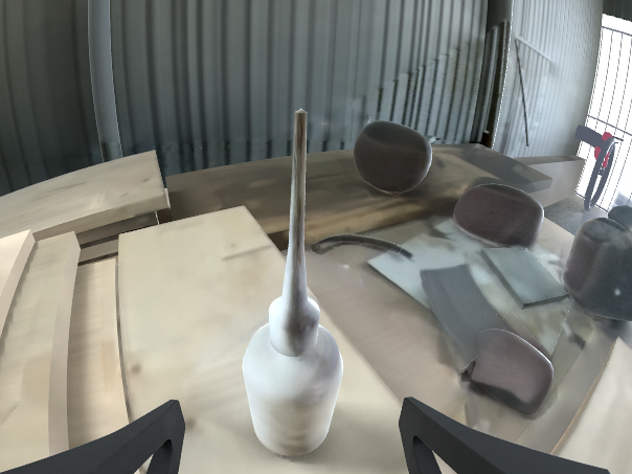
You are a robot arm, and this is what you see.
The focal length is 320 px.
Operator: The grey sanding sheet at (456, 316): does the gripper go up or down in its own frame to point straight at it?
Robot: In the tool frame, pointing straight at the grey sanding sheet at (456, 316) requires the gripper to move down.
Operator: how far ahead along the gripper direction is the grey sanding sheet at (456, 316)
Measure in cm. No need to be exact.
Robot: The grey sanding sheet at (456, 316) is 23 centimeters ahead.
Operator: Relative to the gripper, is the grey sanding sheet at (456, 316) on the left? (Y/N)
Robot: N
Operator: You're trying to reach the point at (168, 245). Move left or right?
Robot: Left!
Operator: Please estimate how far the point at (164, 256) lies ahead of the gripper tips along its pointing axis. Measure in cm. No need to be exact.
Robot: The point at (164, 256) is 19 centimeters ahead.
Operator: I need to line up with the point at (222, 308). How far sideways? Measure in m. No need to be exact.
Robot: For the point at (222, 308): 0.05 meters to the left.
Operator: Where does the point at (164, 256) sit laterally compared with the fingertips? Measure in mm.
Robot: 116 millimeters to the left.
